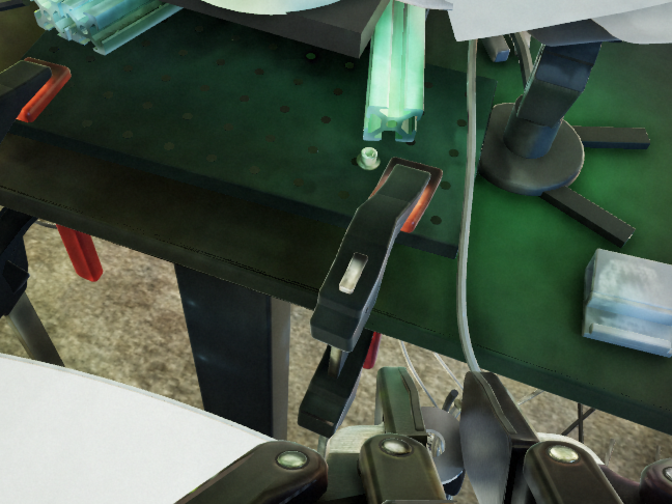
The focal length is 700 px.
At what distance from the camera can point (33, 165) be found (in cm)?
39.6

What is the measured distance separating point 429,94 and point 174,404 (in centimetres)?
23.6

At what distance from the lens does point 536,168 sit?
15.78 inches

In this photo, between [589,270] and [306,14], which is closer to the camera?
[589,270]

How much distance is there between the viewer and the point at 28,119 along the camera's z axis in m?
0.396

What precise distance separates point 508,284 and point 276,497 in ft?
0.909

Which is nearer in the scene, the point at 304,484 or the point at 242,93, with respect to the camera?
the point at 304,484

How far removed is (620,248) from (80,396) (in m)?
0.292

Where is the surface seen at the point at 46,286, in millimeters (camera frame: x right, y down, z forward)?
(-503, 60, 1207)

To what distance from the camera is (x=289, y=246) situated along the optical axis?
373mm

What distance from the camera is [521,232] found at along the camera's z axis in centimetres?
38.7

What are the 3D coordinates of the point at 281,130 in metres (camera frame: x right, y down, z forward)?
(-0.032, -0.071, 0.405)

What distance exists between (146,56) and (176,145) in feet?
0.267

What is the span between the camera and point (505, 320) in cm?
35.4

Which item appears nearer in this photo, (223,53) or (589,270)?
(589,270)

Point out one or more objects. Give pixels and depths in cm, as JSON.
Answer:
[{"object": "grey stepped block", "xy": [620, 301], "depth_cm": 34.7}, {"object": "cord", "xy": [462, 253], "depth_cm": 34.5}, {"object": "black stand", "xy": [526, 156], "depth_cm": 40.3}]

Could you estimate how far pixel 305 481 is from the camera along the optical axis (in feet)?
0.369

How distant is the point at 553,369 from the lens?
0.339m
